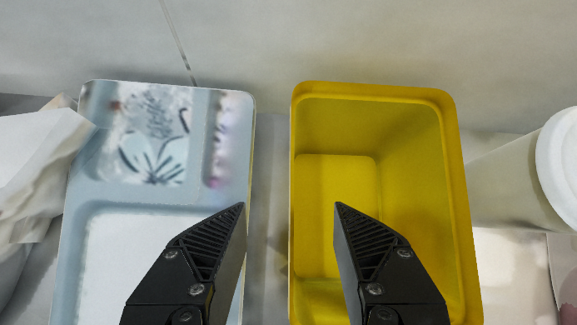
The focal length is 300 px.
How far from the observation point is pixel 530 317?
0.276 m

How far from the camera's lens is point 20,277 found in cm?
24.4

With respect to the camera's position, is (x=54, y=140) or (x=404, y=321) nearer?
(x=404, y=321)

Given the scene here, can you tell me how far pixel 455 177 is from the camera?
194 millimetres

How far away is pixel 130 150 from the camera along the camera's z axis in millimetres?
221

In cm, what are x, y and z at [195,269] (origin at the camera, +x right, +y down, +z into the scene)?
(-3.2, 3.7, 10.5)

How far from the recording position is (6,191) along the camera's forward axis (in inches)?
7.20

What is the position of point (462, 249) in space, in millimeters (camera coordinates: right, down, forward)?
(110, 55, 185)

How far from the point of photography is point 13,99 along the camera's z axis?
10.86 inches

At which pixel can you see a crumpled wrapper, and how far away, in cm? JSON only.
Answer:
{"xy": [29, 227], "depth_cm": 23.3}

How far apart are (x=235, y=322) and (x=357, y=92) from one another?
0.594 ft

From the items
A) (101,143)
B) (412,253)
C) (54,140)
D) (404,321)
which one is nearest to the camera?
(404,321)

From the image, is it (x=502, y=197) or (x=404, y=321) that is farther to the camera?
(x=502, y=197)

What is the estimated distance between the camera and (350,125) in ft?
0.788

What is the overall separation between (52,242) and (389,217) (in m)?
0.288

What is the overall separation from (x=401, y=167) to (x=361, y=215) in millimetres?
128

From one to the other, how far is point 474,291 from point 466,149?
18.0cm

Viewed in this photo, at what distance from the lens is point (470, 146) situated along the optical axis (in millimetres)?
311
